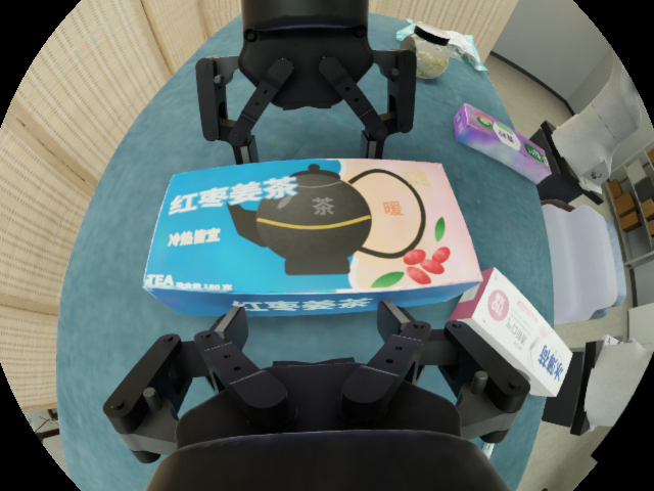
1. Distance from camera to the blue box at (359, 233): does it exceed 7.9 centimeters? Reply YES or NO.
YES.
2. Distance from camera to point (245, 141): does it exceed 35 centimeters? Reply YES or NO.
NO.
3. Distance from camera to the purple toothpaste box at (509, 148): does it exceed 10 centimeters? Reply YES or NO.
YES.
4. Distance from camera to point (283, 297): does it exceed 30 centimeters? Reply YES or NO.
NO.
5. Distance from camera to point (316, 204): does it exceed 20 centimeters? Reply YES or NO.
NO.
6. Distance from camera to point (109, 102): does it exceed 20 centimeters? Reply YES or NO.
YES.
